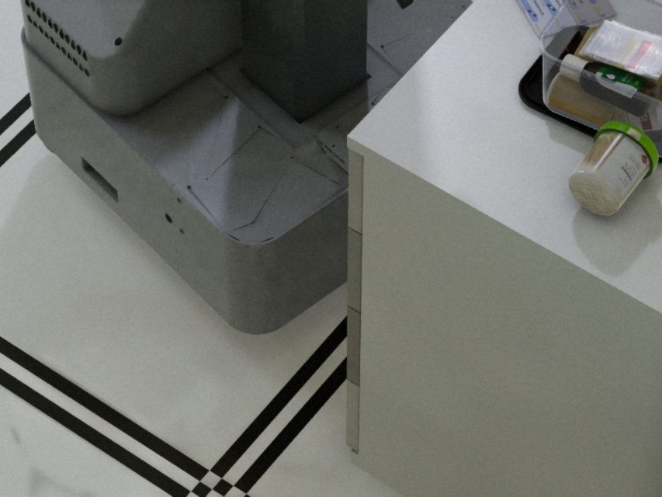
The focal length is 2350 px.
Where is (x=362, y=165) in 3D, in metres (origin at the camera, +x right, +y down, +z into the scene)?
(0.034, -0.088, 2.504)

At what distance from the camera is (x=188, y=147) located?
116.94 inches

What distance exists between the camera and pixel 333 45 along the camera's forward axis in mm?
2931

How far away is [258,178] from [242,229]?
0.082 metres

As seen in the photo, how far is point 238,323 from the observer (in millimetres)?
3015

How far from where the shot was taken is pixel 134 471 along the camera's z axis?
2.980 metres

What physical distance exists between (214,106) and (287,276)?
0.801ft

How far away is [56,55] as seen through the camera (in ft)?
9.889

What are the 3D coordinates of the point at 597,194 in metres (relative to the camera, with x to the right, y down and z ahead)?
(0.271, -0.055, 2.381)

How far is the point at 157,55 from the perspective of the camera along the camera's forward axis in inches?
116.39

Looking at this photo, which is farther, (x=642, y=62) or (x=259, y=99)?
(x=259, y=99)

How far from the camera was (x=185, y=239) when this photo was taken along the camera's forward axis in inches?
117.71

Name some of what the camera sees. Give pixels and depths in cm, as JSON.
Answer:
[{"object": "black case lid", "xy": [527, 92], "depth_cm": 250.5}, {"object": "green lidded swab tub", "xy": [615, 158], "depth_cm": 237.6}, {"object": "clear flat packet", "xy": [635, 57], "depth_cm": 244.9}]

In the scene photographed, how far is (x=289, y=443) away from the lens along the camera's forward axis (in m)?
3.005

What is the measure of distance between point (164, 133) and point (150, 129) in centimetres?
1.8

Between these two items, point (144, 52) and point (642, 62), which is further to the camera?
point (144, 52)

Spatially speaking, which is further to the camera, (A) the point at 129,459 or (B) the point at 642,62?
(A) the point at 129,459

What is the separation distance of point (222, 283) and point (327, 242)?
14.2 centimetres
